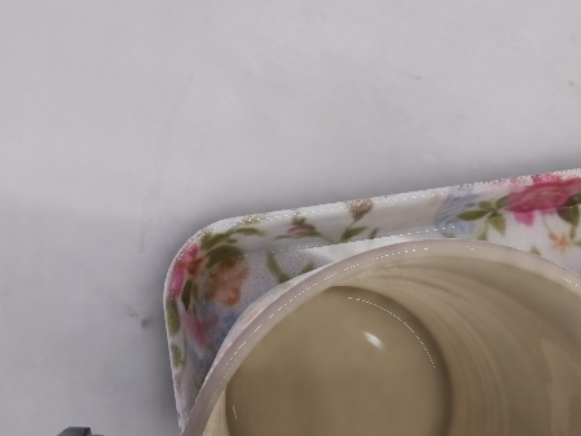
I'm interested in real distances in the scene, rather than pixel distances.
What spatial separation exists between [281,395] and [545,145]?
117 mm

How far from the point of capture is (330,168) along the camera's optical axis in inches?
12.23

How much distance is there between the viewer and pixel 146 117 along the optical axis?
0.306 meters

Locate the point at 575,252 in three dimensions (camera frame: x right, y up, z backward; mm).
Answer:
(90, -11, -314)

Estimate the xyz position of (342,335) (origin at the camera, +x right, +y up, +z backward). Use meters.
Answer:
(0.016, -0.036, -0.298)

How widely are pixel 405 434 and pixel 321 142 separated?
0.306 feet

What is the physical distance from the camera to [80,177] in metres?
0.303

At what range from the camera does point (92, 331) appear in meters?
0.302

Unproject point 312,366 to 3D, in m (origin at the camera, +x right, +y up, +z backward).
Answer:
(0.006, -0.045, -0.296)

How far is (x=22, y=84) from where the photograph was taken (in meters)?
0.302

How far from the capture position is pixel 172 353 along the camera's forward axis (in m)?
0.286

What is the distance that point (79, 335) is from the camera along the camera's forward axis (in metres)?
0.302

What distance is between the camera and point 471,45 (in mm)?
316

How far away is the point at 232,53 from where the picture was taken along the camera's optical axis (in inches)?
12.16

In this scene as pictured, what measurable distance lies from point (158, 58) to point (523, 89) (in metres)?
0.119
